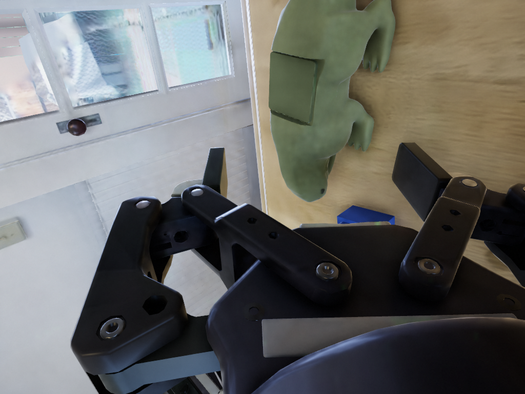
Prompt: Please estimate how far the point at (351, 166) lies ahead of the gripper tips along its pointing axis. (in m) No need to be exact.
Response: approximately 0.03 m

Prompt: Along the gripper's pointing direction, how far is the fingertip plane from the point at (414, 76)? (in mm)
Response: approximately 14 mm

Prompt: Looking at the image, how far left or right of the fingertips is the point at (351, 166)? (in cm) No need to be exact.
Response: 4 cm to the right

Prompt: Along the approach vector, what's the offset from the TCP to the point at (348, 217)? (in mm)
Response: approximately 13 mm

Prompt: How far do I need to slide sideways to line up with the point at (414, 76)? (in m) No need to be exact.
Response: 0.06 m to the right

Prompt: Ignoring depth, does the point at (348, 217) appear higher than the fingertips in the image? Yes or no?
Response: no

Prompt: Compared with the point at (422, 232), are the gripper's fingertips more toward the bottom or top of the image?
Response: top

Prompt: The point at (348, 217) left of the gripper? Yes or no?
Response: no

